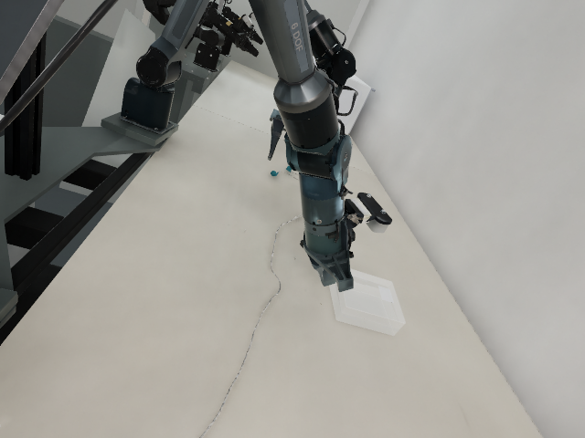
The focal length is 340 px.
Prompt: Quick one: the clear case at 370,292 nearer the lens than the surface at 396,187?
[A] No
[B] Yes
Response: B

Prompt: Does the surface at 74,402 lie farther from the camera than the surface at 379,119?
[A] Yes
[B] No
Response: B

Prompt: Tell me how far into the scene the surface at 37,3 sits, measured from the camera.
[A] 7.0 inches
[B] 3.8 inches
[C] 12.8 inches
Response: A

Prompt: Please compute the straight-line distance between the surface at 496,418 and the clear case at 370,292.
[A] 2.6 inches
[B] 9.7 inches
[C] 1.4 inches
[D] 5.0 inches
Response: B

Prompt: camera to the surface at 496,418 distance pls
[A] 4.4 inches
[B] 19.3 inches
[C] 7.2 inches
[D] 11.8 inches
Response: B

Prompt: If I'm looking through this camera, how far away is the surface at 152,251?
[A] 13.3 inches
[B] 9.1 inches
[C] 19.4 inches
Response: C

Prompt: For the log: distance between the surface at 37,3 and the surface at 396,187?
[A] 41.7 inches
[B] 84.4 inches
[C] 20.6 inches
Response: A

